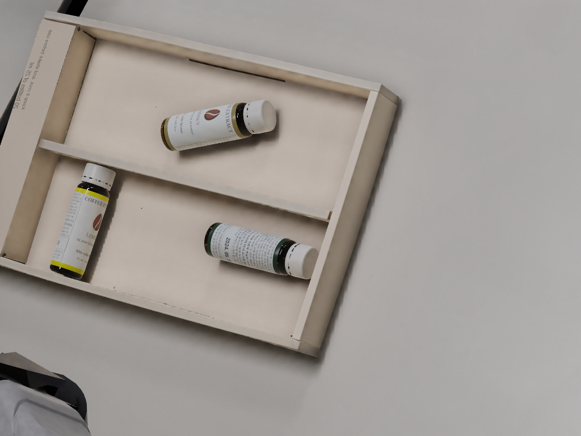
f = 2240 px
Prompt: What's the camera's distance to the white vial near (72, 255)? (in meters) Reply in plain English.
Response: It's about 1.53 m away.

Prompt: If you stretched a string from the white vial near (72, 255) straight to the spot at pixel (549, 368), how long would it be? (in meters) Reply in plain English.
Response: They're about 0.36 m apart.

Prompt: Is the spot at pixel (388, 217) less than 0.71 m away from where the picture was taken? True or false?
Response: False.

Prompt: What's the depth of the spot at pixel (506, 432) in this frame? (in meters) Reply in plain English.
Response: Looks like 1.37 m.

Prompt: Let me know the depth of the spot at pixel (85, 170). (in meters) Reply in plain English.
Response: Approximately 1.55 m.

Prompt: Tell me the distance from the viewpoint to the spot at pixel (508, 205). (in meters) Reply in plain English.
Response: I'd say 1.41 m.

